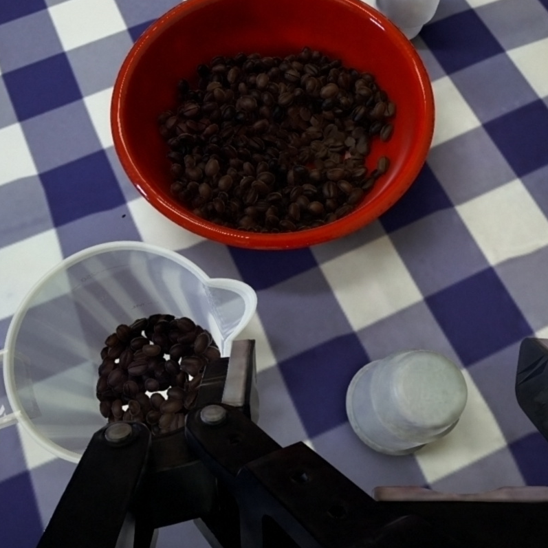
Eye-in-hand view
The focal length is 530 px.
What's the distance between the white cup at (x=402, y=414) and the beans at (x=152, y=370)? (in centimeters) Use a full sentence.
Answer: Measured in 3D, the distance from the white cup at (x=402, y=414) to the beans at (x=152, y=370) is 12.3 centimeters.
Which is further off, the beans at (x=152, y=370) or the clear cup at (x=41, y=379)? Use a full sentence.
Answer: As for the beans at (x=152, y=370) and the clear cup at (x=41, y=379), the farther away is the beans.
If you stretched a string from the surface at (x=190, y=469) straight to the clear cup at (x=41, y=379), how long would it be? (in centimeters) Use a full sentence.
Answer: Taking depth into account, the surface at (x=190, y=469) and the clear cup at (x=41, y=379) are 13.4 centimeters apart.
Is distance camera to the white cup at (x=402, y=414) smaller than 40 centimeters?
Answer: yes
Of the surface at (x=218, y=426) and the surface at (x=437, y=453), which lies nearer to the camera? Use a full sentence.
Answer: Checking the surface at (x=218, y=426) against the surface at (x=437, y=453), the one with less depth is the surface at (x=218, y=426).
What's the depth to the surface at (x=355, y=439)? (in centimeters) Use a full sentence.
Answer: The distance from the camera to the surface at (x=355, y=439) is 26.7 centimeters.
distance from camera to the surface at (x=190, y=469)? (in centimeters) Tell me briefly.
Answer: The depth of the surface at (x=190, y=469) is 10.7 centimeters.
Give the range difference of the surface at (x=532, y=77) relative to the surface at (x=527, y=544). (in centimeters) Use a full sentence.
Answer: From the camera, the surface at (x=532, y=77) is more distant than the surface at (x=527, y=544) by 25.7 centimeters.
